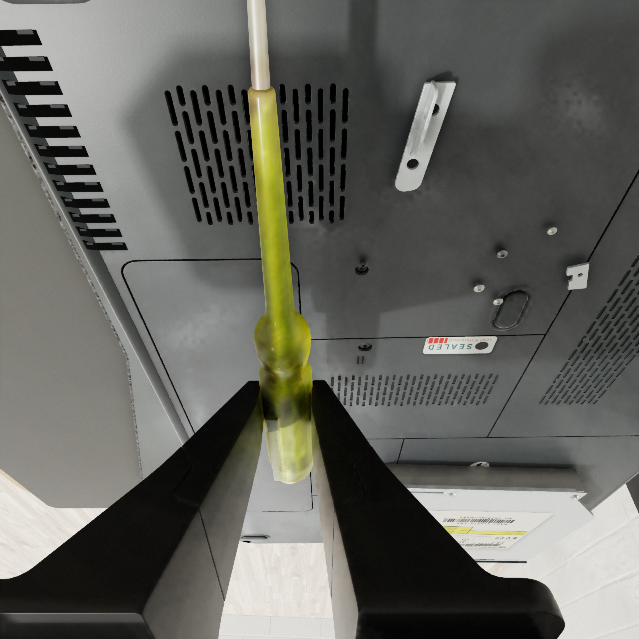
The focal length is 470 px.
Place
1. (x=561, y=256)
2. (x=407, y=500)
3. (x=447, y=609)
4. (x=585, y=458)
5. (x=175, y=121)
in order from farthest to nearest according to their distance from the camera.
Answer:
(x=585, y=458)
(x=561, y=256)
(x=175, y=121)
(x=407, y=500)
(x=447, y=609)

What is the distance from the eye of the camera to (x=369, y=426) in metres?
0.21

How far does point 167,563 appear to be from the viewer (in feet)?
0.23

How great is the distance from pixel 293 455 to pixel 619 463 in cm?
19.5

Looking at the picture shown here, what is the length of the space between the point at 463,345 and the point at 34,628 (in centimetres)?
13.9

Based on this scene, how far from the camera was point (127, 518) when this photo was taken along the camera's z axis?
77 mm

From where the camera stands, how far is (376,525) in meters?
0.08

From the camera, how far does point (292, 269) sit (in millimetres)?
137

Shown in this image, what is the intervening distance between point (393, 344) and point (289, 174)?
75 mm

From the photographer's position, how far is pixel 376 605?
0.06m

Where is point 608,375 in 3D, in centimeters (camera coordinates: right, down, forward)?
(11.2, 2.1, 18.0)

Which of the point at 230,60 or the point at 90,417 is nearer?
the point at 230,60

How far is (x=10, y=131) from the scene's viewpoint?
0.482 feet

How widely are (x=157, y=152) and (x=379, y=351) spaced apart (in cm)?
9.8

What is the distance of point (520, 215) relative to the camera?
4.83 inches

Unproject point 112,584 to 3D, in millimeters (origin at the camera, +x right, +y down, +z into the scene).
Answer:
(-29, 37, 65)

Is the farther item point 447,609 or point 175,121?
point 175,121

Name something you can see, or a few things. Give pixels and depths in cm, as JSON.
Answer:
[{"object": "small silver bracket", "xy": [571, 270], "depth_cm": 13.5}, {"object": "long silver bracket", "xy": [424, 135], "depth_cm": 9.9}]
